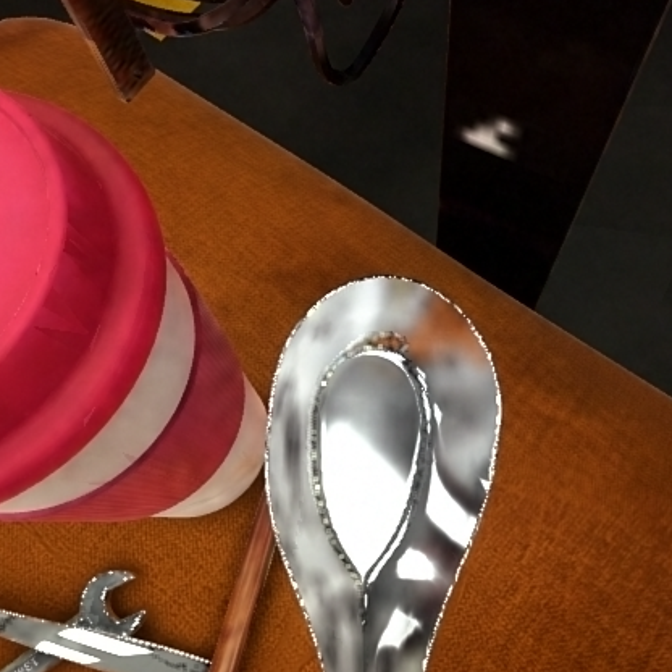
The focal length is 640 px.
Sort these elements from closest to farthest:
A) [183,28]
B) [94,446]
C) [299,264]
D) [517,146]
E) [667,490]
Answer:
[94,446] < [183,28] < [667,490] < [517,146] < [299,264]

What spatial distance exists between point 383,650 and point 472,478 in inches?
1.43

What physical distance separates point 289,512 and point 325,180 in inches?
12.03

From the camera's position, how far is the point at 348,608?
0.119 metres

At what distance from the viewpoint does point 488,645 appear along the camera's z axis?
0.244m

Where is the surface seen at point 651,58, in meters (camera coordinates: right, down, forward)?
(0.452, -0.394, 0.874)

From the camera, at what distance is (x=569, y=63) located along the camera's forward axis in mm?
250

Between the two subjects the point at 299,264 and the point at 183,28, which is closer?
the point at 183,28

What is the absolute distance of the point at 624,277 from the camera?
2.492ft

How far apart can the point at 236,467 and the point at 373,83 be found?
78.4cm

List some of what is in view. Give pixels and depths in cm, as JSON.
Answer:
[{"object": "silver serving spoon", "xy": [380, 499], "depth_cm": 12.7}]

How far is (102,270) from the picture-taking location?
13.1cm

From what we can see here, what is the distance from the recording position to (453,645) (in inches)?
9.71

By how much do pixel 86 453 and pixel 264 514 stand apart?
13.5 cm

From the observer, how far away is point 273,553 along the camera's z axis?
0.271 metres

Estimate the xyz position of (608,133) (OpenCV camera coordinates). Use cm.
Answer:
(12.0, -8.9, 27.0)

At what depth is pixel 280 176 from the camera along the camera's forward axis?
1.245 ft

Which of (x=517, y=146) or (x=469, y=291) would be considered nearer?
(x=517, y=146)
